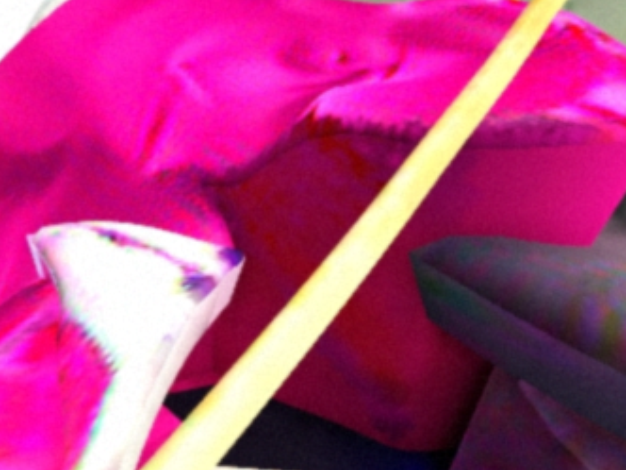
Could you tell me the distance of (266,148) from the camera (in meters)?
0.179

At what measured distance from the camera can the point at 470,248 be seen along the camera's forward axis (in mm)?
163

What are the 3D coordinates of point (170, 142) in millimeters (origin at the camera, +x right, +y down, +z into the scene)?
(-62, -41, 205)

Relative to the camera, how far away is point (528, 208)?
0.527 ft

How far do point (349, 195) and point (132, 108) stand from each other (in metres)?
0.117

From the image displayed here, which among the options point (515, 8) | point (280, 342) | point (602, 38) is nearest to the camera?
point (280, 342)

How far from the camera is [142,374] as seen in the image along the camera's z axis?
9.7cm

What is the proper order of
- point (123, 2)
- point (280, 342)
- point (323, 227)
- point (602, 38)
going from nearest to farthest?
point (280, 342) < point (323, 227) < point (602, 38) < point (123, 2)

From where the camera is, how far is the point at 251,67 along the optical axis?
0.764 feet

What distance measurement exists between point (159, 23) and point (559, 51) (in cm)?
20.6

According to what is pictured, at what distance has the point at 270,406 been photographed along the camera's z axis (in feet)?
0.849

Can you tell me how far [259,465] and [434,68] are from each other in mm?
203

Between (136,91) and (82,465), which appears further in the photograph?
(136,91)

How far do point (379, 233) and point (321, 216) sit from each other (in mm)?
95

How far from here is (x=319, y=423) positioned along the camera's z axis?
0.835 feet

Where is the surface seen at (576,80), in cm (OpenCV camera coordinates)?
(10.9, -6.5, 18.2)

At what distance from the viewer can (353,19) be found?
0.885 ft

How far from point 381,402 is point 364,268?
16.5cm

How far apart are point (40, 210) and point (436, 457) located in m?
0.233

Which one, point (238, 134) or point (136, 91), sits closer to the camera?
point (238, 134)

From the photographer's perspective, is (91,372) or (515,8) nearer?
(91,372)

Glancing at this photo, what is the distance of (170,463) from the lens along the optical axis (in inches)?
2.68

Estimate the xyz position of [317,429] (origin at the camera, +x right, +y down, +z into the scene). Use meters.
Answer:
(0.004, 0.101, 0.251)
